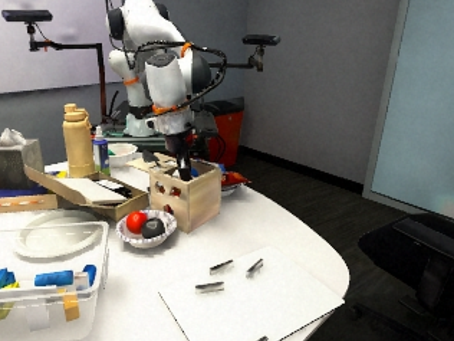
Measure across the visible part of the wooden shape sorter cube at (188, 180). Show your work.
Real size: about 20.4 cm
Edges: (150, 202), (215, 166)
Size in pixels = sqrt((215 - 150)^2 + (202 - 166)^2) = 74 px
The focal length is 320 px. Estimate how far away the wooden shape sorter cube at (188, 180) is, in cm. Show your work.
Distance from the camera = focal length * real size / size in pixels = 320 * 20.4 / 74 = 88.2 cm
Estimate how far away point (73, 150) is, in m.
1.131
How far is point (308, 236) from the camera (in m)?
0.821
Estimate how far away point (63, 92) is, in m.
2.307
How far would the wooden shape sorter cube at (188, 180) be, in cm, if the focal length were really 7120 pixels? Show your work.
Distance from the camera = focal length * real size / size in pixels = 7120 * 20.4 / 74 = 1962.8 cm
